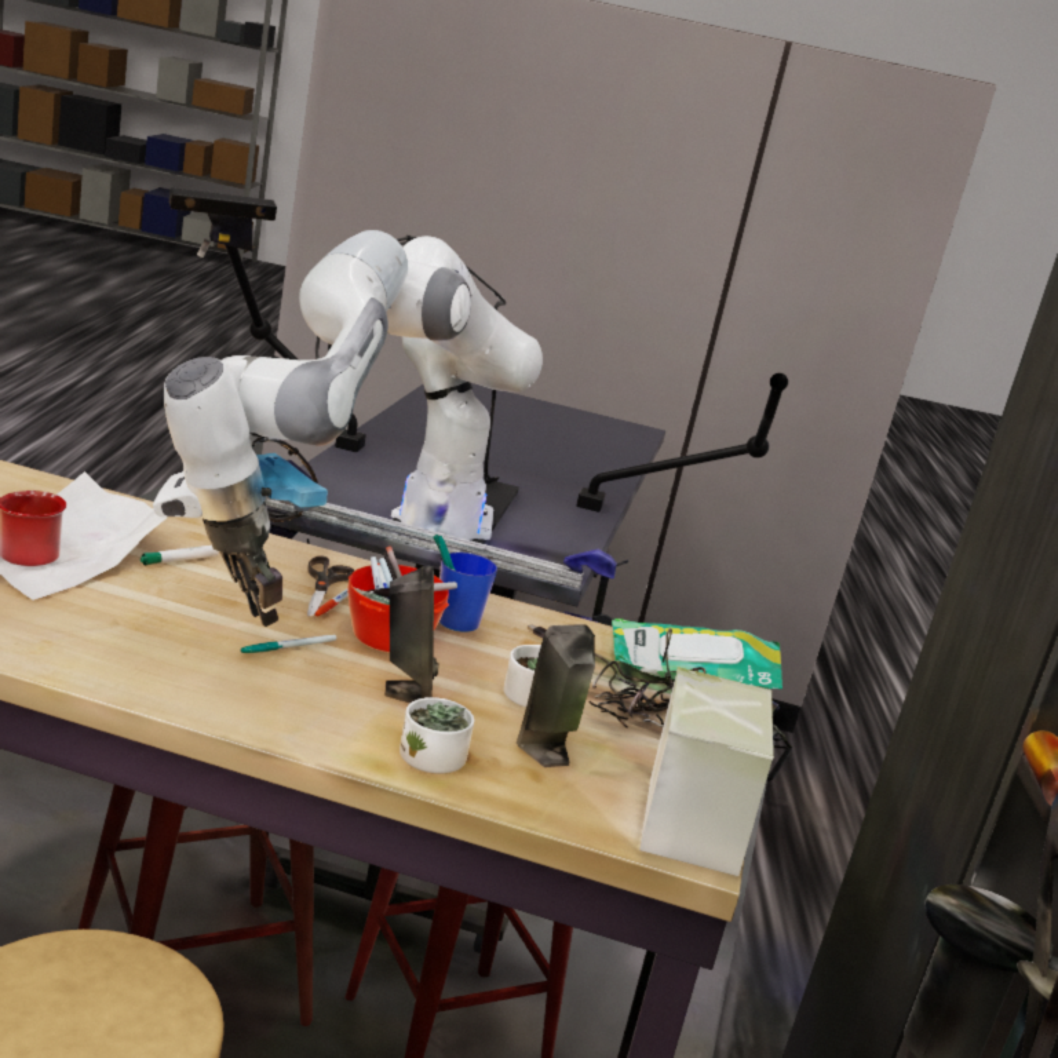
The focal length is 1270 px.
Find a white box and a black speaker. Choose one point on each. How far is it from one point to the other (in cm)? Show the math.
White box: pixel (711, 821), depth ≈ 137.6 cm
Black speaker: pixel (562, 693), depth ≈ 148.2 cm
Offset across the image ≈ 20.2 cm
Depth offset = 148.2 − 137.6 = 10.6 cm
Distance = √(offset across the image² + depth offset²) = √(20.2² + 10.6²) = 22.8 cm
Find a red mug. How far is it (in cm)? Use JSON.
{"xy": [25, 537], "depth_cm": 173.7}
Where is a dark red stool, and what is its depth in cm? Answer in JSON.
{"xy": [429, 996], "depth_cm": 216.4}
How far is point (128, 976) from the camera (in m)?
1.532
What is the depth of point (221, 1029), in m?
1.483
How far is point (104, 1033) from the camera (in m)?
1.443
